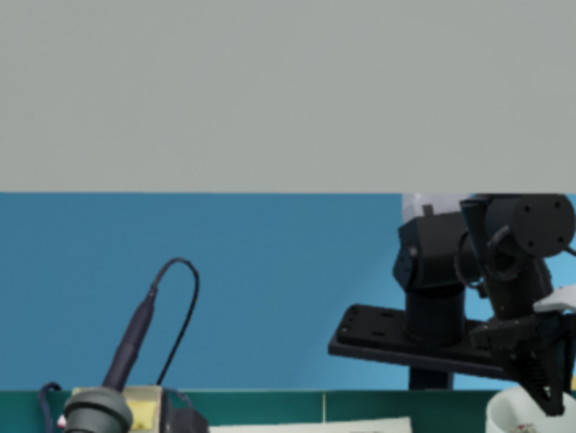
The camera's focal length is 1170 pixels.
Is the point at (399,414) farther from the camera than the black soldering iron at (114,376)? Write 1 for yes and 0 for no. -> 1
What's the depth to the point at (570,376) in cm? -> I'd estimate 102.0 centimeters.
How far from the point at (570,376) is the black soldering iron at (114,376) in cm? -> The distance is about 40.0 centimeters.
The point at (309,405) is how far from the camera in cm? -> Close to 114.0 centimeters.
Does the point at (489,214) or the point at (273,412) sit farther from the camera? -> My answer is the point at (273,412).
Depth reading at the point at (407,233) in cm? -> The point at (407,233) sits about 116.0 centimeters away.
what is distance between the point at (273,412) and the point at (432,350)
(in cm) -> Somewhere around 18.2 centimeters.
